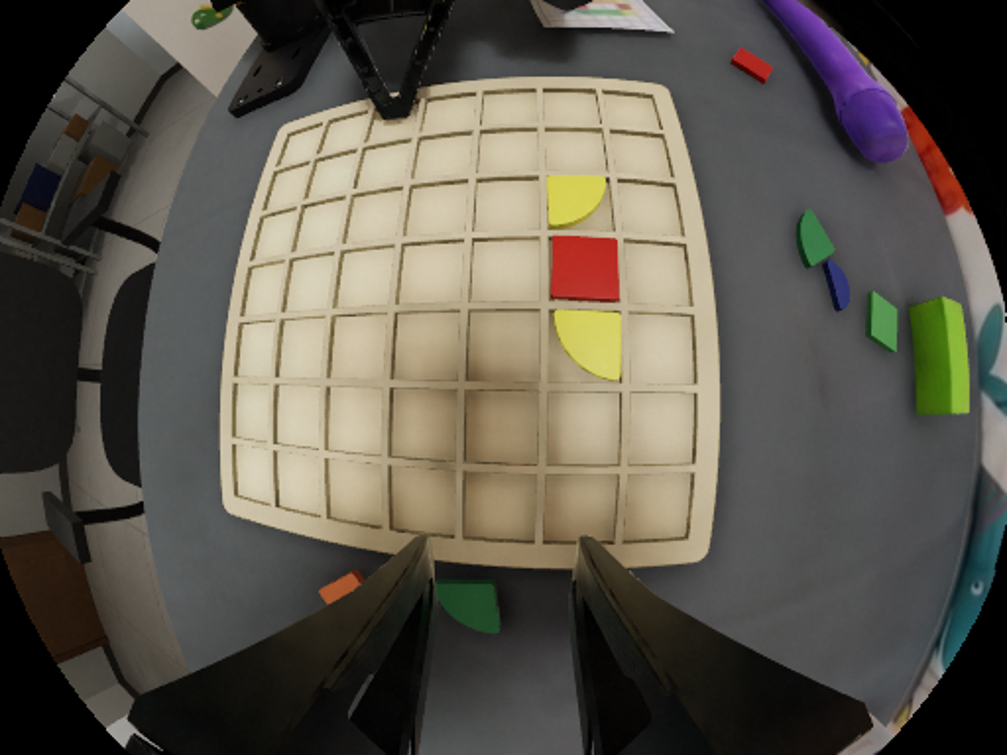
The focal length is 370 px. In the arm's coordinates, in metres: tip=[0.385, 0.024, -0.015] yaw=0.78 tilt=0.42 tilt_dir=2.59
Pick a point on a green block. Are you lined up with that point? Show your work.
Green block: at (915, 325)
Where the gripper would land: (513, 516)
Offset right in the image ≈ 0.230 m
Offset up in the image ≈ 0.079 m
Image right, in the arm's axes = (cos(yaw), sin(yaw)) = (cos(0.78), sin(0.78)) = (0.711, 0.703)
Image up, in the arm's axes = (-sin(yaw), cos(yaw)) = (-0.703, 0.711)
Move = offset right * image right + offset up * image up = 0.230 * (0.711, 0.703) + 0.079 * (-0.703, 0.711) = (0.108, 0.218) m
Target = tip + move = (0.385, 0.024) + (0.108, 0.218) = (0.493, 0.242) m
Distance to move = sqrt(0.108^2 + 0.218^2) = 0.243 m
Lined up (within 0.02 m)? 0.243 >= 0.02, so no
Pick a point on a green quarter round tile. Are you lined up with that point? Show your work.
Green quarter round tile: at (480, 600)
Where the gripper would land: (513, 516)
Offset right in the image ≈ -0.012 m
Offset up in the image ≈ -0.036 m
Image right, in the arm's axes = (cos(yaw), sin(yaw)) = (cos(0.78), sin(0.78)) = (0.711, 0.703)
Image up, in the arm's axes = (-sin(yaw), cos(yaw)) = (-0.703, 0.711)
Move = offset right * image right + offset up * image up = -0.012 * (0.711, 0.703) + (-0.036) * (-0.703, 0.711) = (0.017, -0.034) m
Target = tip + move = (0.385, 0.024) + (0.017, -0.034) = (0.402, -0.010) m
Distance to move = sqrt(0.017^2 + (-0.034)^2) = 0.038 m
Lined up (within 0.02 m)? 0.038 >= 0.02, so no
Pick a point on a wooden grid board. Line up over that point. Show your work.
Wooden grid board: at (337, 370)
Where the gripper would land: (513, 516)
Offset right in the image ≈ -0.073 m
Offset up in the image ≈ 0.055 m
Image right, in the arm's axes = (cos(yaw), sin(yaw)) = (cos(0.78), sin(0.78)) = (0.711, 0.703)
Image up, in the arm's axes = (-sin(yaw), cos(yaw)) = (-0.703, 0.711)
Move = offset right * image right + offset up * image up = -0.073 * (0.711, 0.703) + 0.055 * (-0.703, 0.711) = (-0.091, -0.012) m
Target = tip + move = (0.385, 0.024) + (-0.091, -0.012) = (0.294, 0.012) m
Distance to move = sqrt((-0.091)^2 + (-0.012)^2) = 0.092 m
Already lined up (within 0.02 m)? 0.092 >= 0.02, so no
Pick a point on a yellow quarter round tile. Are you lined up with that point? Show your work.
Yellow quarter round tile: at (587, 339)
Where the gripper would land: (513, 516)
Offset right in the image ≈ 0.027 m
Offset up in the image ≈ 0.064 m
Image right, in the arm's axes = (cos(yaw), sin(yaw)) = (cos(0.78), sin(0.78)) = (0.711, 0.703)
Image up, in the arm's axes = (-sin(yaw), cos(yaw)) = (-0.703, 0.711)
Move = offset right * image right + offset up * image up = 0.027 * (0.711, 0.703) + 0.064 * (-0.703, 0.711) = (-0.026, 0.064) m
Target = tip + move = (0.385, 0.024) + (-0.026, 0.064) = (0.359, 0.088) m
Distance to move = sqrt((-0.026)^2 + 0.064^2) = 0.069 m
Lined up (within 0.02 m)? 0.069 >= 0.02, so no
